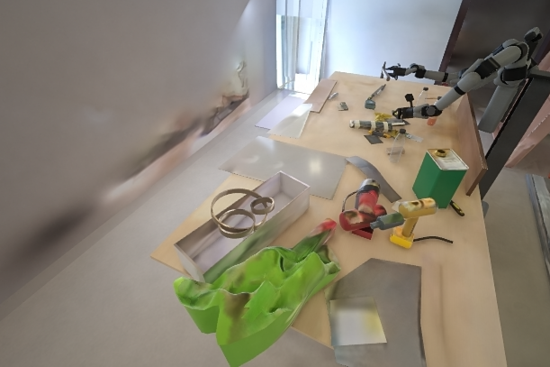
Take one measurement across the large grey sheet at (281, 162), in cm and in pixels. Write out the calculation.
True size: about 61.9 cm
Edge pixels: (239, 151), (341, 179)
Size in the image = sqrt((341 - 239)^2 + (179 - 151)^2) = 106 px
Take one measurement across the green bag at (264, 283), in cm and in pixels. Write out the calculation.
True size: about 39.7 cm
Edge pixels: (199, 329), (305, 256)
Size in the image = sqrt((305 - 199)^2 + (329 - 256)^2) = 129 px
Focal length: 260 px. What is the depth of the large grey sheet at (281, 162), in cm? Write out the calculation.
Distance = focal length * true size / size in the image = 260 * 61.9 / 106 = 151.8 cm
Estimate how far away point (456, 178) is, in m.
1.096
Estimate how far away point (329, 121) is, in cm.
188.4
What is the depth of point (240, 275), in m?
0.806
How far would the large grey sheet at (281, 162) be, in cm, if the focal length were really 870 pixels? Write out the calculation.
Distance = focal length * true size / size in the image = 870 * 61.9 / 106 = 508.0 cm
